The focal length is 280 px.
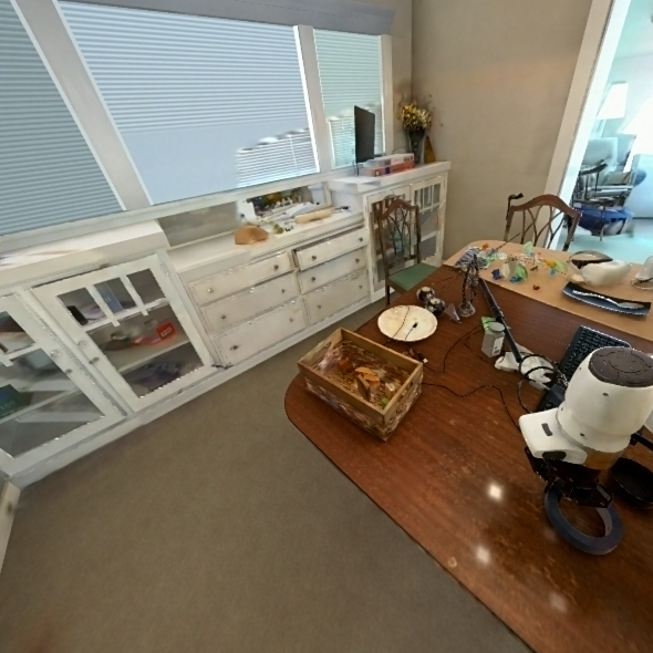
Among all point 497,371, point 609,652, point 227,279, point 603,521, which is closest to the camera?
point 609,652

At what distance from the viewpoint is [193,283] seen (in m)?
1.723

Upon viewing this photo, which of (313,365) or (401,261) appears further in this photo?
(401,261)

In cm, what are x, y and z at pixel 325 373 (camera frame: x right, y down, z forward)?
(1.4, 14.2, 92.2)

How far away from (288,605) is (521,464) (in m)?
1.037

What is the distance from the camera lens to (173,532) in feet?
4.643

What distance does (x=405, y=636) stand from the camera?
0.984 meters

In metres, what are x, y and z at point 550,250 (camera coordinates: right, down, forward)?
(1.232, -0.422, 1.319)

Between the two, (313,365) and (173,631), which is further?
(173,631)

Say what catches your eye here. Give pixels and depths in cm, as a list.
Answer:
- white furniture (329, 294): 230.9 cm
- blue tape roll (579, 538): 45.3 cm
- wooden container (331, 390): 75.6 cm
- artificial flowers (512, 260): 117.9 cm
- white cupboard (105, 304): 156.3 cm

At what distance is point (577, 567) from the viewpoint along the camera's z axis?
18.07 inches

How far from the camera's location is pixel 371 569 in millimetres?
1137

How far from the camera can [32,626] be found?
1276mm

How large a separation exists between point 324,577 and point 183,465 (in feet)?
3.076

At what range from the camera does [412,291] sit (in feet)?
4.044

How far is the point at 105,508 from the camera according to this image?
1.577 m

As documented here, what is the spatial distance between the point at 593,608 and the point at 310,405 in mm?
657

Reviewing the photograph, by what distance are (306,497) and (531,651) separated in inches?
43.12
